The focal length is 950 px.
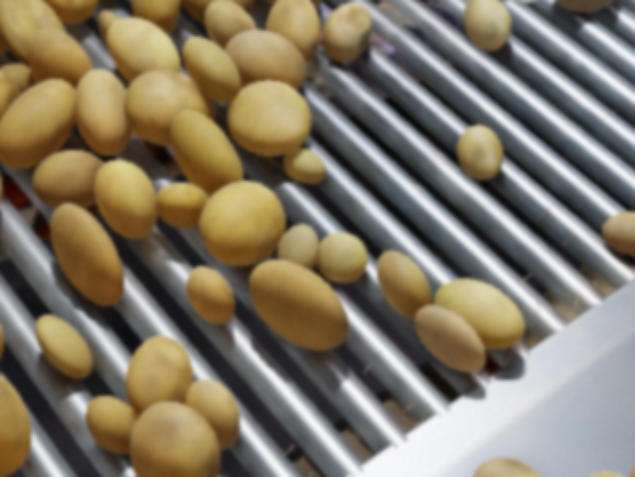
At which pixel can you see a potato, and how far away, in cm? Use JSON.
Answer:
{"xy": [289, 311], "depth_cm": 51.7}

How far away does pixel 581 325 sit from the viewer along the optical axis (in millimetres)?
553

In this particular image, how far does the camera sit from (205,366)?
0.540m

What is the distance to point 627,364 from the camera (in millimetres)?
535

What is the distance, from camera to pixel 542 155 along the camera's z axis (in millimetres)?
647

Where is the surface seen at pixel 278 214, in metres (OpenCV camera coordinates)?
(-0.022, -0.013, 0.577)

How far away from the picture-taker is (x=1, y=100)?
2.054ft

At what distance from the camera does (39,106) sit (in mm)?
612

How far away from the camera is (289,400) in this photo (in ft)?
1.712

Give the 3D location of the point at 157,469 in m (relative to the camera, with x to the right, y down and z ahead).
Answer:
(-0.078, 0.113, 0.462)

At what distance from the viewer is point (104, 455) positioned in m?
0.502
